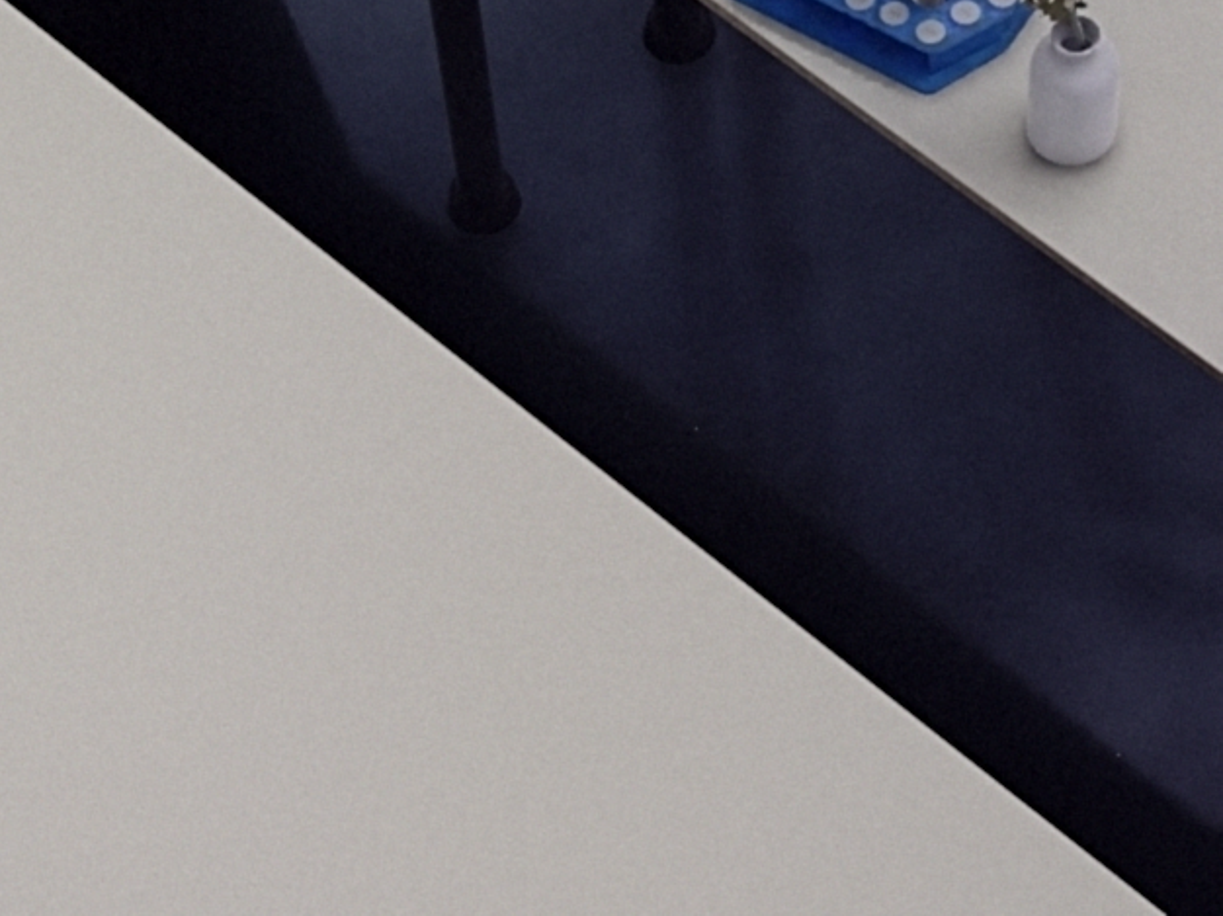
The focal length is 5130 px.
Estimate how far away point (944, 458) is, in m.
5.102
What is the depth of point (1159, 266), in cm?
430.9
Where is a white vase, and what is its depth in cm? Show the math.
Position in the image: (1089, 98)
Endpoints: (1027, 88), (1119, 88)
Apparent span = 1119 - 1027 = 92 px
Actual span ≈ 7.7 cm
Distance from the camera = focal length * actual span / apparent span = 5130 * 7.7 / 92 = 429.4 cm
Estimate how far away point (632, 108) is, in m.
5.391
